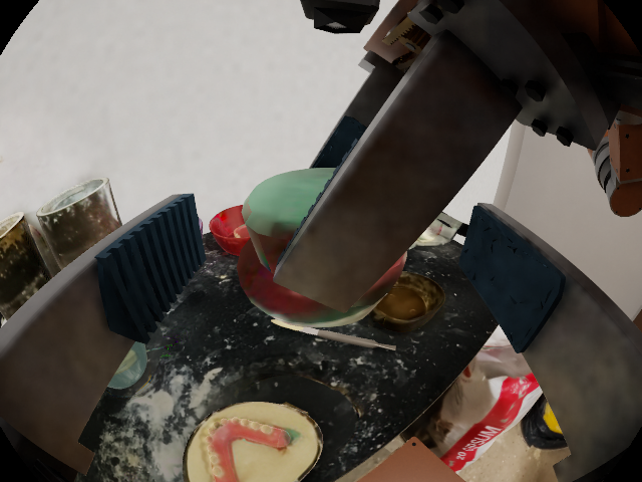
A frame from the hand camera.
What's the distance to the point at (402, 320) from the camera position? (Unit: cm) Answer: 23.6 cm.
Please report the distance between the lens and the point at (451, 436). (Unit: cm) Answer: 49.9 cm.
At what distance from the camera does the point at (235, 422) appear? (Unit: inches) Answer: 5.4 in.
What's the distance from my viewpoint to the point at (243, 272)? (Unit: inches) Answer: 4.0 in.
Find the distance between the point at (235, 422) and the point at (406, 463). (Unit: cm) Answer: 64.7 cm.
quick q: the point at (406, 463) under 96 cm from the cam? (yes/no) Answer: Yes.
